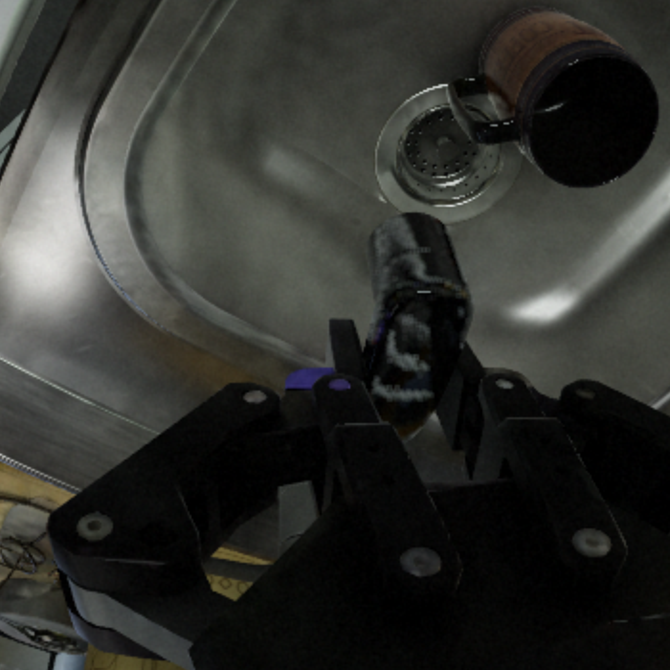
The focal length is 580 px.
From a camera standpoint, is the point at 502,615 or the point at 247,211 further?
the point at 247,211

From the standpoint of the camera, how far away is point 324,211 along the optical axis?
423mm

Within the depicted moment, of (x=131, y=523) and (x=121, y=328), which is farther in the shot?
(x=121, y=328)

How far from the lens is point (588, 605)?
0.07m

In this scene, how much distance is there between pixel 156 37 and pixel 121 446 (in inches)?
9.99

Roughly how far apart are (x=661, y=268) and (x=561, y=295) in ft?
0.32

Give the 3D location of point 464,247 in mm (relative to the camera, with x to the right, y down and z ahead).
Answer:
(108, -70, 470)

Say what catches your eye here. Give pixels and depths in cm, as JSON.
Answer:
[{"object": "cylinder", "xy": [399, 357], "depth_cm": 13.8}]

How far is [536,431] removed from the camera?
10.3 centimetres

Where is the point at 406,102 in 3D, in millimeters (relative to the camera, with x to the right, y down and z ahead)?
(53, -162, 383)

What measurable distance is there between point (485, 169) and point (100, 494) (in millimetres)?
417

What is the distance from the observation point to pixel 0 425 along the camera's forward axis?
11.90 inches

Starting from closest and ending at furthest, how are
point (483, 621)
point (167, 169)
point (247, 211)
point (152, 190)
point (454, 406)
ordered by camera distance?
point (483, 621), point (454, 406), point (152, 190), point (167, 169), point (247, 211)

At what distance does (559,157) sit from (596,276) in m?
0.17

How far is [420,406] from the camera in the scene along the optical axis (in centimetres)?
15.6

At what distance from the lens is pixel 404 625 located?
0.07m

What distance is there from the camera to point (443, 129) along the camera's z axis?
428 mm

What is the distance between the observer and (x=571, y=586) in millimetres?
73
